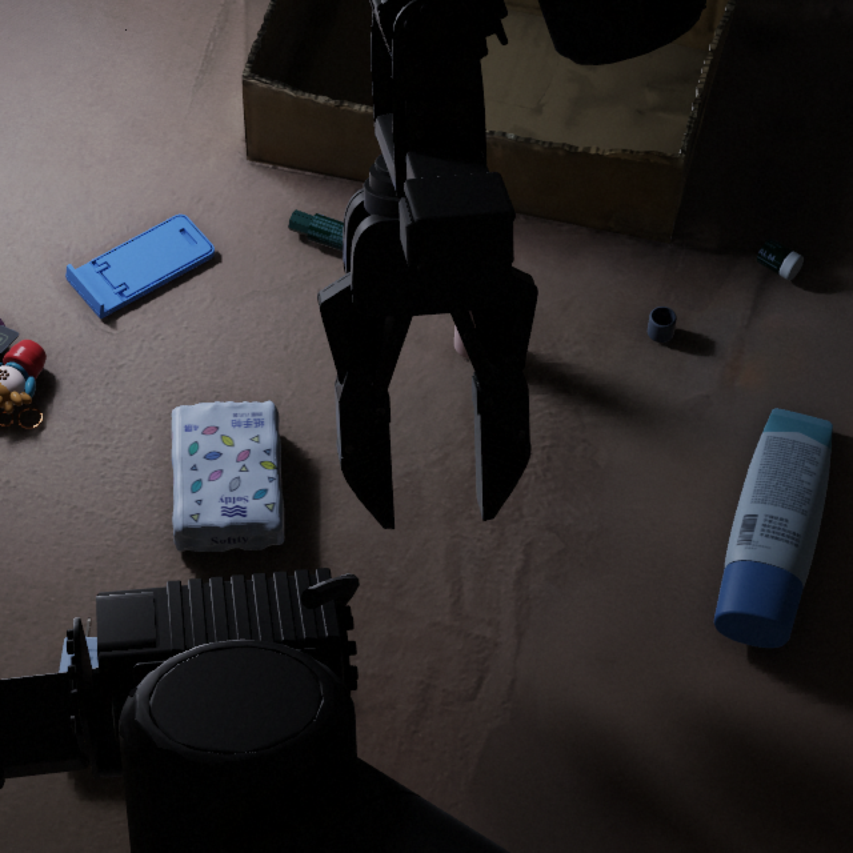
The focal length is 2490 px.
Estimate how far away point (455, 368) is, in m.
1.384
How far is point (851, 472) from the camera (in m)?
1.351
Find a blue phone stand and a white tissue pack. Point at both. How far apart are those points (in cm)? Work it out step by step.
Blue phone stand: pixel (108, 283), depth ≈ 140.6 cm
White tissue pack: pixel (208, 445), depth ≈ 131.6 cm
Difference in the image plane ≈ 11.2 cm
Depth difference = 140.6 - 131.6 = 9.0 cm
Straight-line distance = √(difference in the image plane² + depth difference²) = √(11.2² + 9.0²) = 14.4 cm
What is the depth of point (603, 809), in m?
1.228
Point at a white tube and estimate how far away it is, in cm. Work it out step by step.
Location: (775, 501)
Opposite edges: (743, 485), (823, 505)
Span in pixels = √((823 - 743)² + (505 - 485)²) = 82 px
Physical span ≈ 4.3 cm
Depth = focal length × physical span / span in pixels = 2490 × 4.3 / 82 = 130.6 cm
